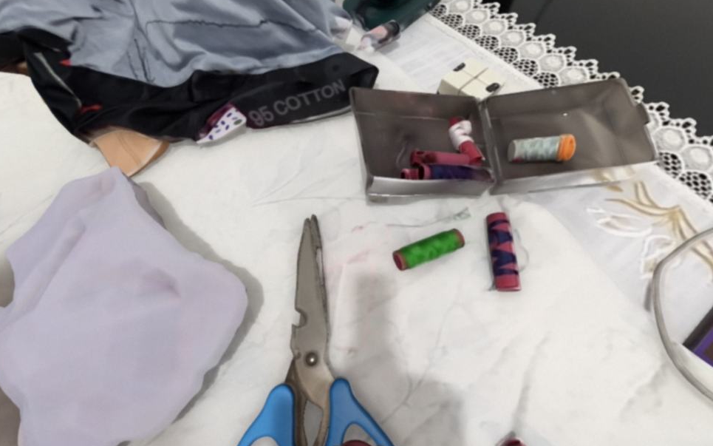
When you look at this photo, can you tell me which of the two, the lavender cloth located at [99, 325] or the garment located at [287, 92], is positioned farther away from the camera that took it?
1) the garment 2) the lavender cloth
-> 1)
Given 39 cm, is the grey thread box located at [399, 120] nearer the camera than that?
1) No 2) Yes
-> 2)
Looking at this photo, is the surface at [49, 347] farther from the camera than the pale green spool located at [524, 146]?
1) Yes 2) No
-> 2)
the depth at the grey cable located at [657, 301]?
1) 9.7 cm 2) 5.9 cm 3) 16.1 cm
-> 3)
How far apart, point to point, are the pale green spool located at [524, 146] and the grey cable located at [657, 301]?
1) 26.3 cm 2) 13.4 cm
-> 2)
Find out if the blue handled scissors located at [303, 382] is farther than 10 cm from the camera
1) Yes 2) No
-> 1)
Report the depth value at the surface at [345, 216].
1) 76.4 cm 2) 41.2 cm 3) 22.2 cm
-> 3)
